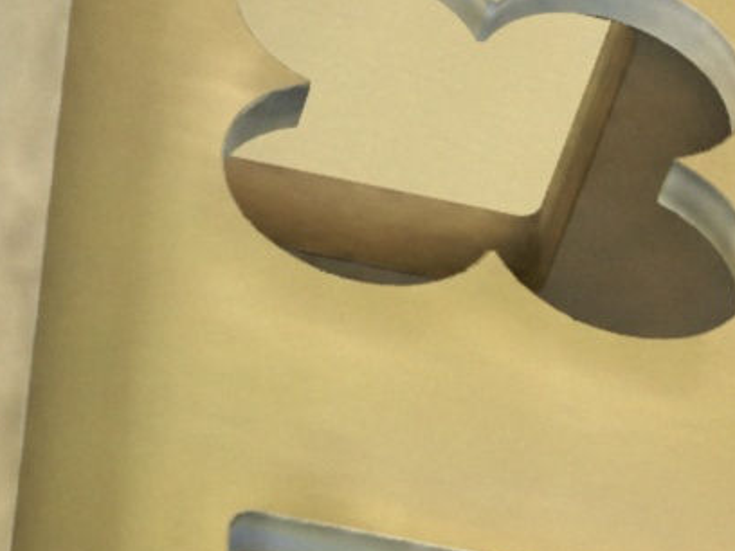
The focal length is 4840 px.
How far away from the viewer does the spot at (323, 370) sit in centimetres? 31.8
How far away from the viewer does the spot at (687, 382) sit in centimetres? 32.6
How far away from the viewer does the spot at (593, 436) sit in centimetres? 32.0
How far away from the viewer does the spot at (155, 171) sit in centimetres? 32.8
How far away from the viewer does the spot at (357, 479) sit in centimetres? 31.1
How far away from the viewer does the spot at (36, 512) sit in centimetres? 30.2
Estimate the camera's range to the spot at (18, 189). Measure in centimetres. 30.7
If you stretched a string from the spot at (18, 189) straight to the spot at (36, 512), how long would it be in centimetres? 2.1
